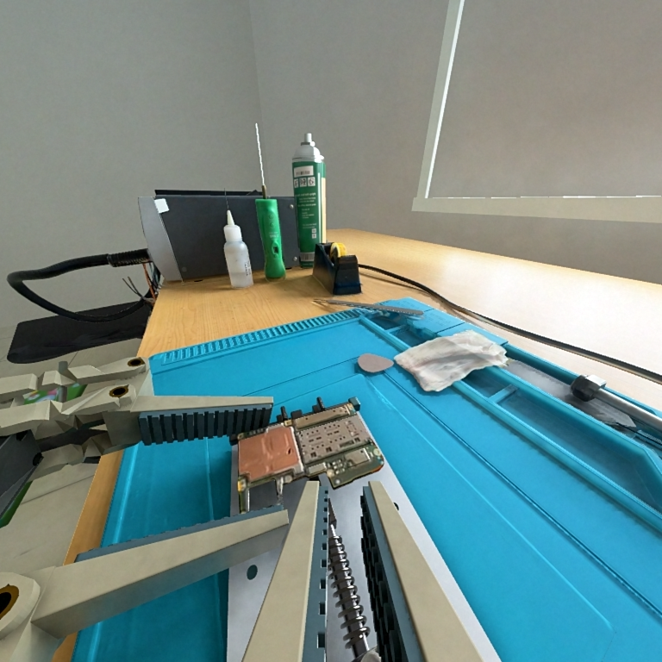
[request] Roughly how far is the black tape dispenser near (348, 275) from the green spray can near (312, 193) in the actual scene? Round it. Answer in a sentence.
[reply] The distance of the black tape dispenser near (348, 275) from the green spray can near (312, 193) is about 8 inches.
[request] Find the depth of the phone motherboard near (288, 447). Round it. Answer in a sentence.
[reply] The camera sees the phone motherboard near (288, 447) at a depth of 4 inches.
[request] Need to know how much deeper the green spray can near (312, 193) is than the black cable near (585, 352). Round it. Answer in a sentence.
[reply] Subtracting the depth of the black cable near (585, 352) from that of the green spray can near (312, 193) gives 9 inches.
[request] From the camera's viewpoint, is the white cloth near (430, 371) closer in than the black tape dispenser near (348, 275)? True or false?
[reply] true
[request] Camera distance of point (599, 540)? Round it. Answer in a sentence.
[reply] The camera's distance to point (599, 540) comes out to 4 inches.
